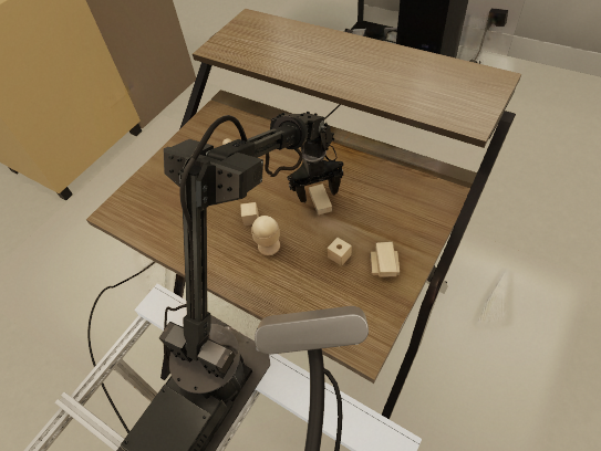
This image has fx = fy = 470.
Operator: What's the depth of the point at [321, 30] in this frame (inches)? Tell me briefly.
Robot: About 39.8 inches from the camera.
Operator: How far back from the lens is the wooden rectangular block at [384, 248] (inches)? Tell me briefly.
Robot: Approximately 31.2 inches.
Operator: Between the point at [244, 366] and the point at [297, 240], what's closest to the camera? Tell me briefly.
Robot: the point at [244, 366]
